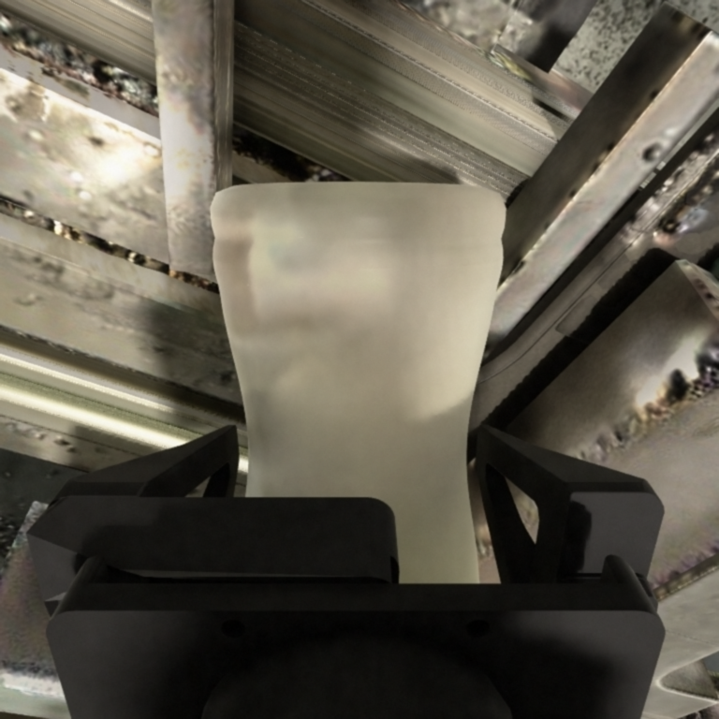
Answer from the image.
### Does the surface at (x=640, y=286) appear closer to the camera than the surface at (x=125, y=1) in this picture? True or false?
false

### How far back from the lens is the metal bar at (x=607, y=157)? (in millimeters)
164 mm.

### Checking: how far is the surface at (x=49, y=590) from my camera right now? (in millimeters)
The depth is 119 mm.

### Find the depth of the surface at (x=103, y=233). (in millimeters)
I'd estimate 216 mm.

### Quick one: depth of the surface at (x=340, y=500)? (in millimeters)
The surface at (x=340, y=500) sits about 120 mm away.

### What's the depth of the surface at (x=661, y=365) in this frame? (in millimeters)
178 mm from the camera.

